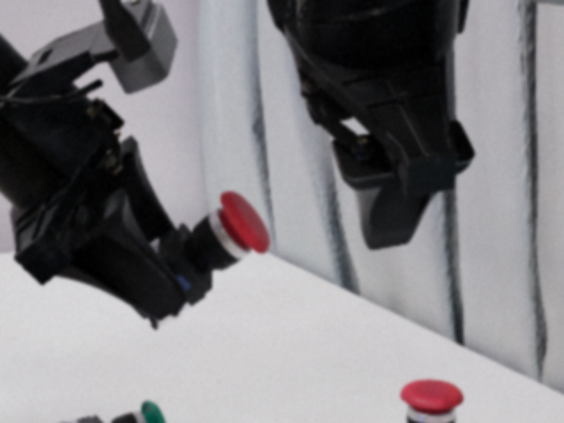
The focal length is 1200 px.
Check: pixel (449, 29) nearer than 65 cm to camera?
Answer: yes
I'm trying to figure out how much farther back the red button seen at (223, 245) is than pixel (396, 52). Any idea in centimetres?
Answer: ~14.2 cm
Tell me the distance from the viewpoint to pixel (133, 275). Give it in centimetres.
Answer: ~61.2 cm
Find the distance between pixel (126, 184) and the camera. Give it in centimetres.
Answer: ~64.2 cm
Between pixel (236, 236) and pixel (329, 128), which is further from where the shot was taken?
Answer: pixel (236, 236)
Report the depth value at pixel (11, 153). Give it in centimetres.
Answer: ~57.9 cm
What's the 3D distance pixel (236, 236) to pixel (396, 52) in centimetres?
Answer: ~17.6 cm
